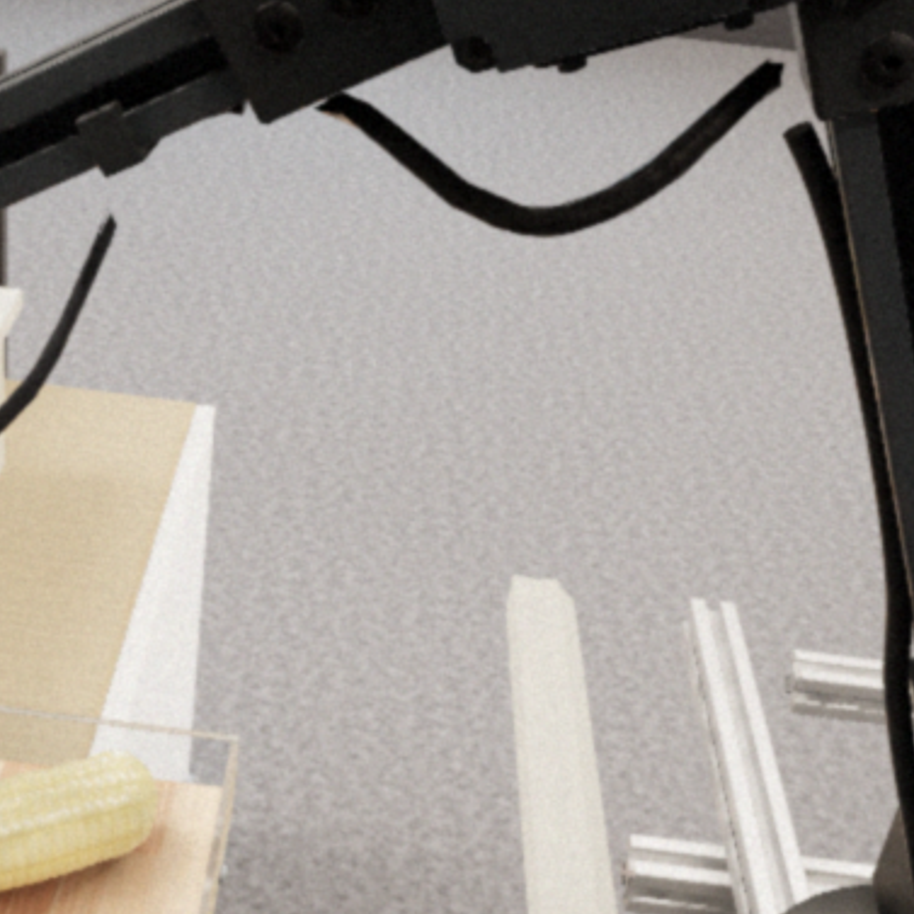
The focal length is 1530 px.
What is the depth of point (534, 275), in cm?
226.9
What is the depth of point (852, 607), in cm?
160.5
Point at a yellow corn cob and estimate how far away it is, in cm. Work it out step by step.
Position in the image: (93, 806)
Edge pixels: (5, 778), (33, 882)
Size in pixels = √((33 − 5)² + (882 − 778)²) = 108 px
Physical size ≈ 3.3 cm
Distance from the camera = focal length × physical size ÷ size in pixels = 1530 × 3.3 ÷ 108 = 46.8 cm
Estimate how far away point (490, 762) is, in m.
1.346
